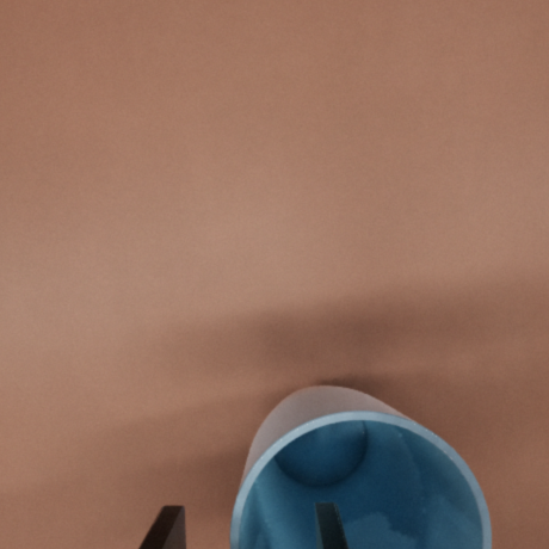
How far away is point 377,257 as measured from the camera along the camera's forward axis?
24.1cm

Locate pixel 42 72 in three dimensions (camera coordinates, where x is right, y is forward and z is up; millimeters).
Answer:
(-120, 242, 104)

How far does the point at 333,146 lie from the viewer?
24.4cm

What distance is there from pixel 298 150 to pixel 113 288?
121mm

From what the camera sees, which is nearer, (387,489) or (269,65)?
(387,489)

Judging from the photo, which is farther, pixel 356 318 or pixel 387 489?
pixel 356 318

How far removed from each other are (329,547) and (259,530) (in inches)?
2.32

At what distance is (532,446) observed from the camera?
237 mm

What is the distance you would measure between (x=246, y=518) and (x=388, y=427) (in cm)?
8.0

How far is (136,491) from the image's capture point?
0.230 m

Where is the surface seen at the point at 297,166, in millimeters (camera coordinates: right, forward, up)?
(12, 243, 56)

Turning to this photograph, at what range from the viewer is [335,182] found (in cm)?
24.3

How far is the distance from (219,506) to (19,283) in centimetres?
15.8

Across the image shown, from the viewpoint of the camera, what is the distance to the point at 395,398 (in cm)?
23.7

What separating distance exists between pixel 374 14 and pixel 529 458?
24.8cm

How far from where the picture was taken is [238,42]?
246mm

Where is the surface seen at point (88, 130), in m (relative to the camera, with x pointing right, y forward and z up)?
(-0.096, 0.241, 0.074)

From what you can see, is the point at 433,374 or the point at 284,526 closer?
the point at 284,526

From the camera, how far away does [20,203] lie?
0.238 metres

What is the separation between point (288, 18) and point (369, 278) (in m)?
0.141

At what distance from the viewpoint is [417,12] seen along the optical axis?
0.250 m
